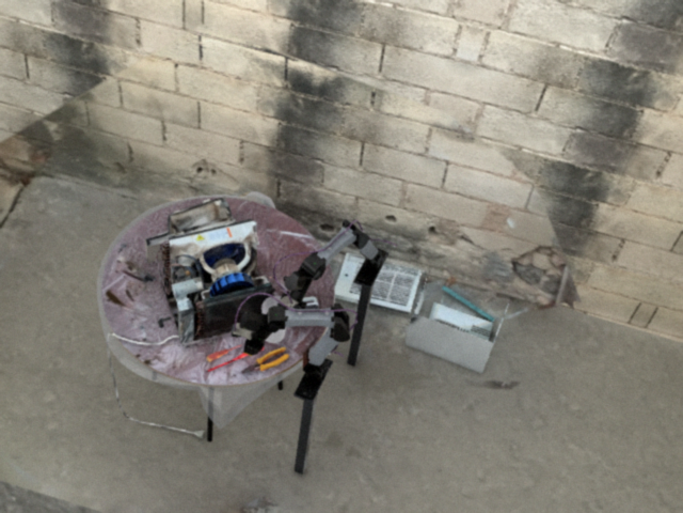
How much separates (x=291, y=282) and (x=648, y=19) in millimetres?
1680

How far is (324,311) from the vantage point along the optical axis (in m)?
4.050

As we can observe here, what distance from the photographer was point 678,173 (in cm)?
475.5

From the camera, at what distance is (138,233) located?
4767mm

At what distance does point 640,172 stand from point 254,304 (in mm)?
1784

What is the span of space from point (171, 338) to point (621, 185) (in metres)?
2.080

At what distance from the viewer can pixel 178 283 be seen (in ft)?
14.045

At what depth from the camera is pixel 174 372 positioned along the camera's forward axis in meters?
4.362

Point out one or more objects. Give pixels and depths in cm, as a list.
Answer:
- yellow handled pliers (267,366): 440.4 cm
- open rectangular box (421,336): 534.2 cm

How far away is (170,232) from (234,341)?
21.33 inches

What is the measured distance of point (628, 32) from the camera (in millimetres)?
4266

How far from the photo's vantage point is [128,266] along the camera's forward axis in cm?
465.4

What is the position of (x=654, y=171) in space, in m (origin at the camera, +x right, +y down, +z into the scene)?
(1.354, -0.367, 4.783)

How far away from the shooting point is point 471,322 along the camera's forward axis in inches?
218.57

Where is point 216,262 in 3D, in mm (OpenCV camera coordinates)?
(-506, 24, 4464)

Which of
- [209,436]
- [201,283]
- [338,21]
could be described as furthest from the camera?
[209,436]

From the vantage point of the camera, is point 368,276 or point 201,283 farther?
point 368,276

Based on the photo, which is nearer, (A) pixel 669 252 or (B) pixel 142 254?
(B) pixel 142 254
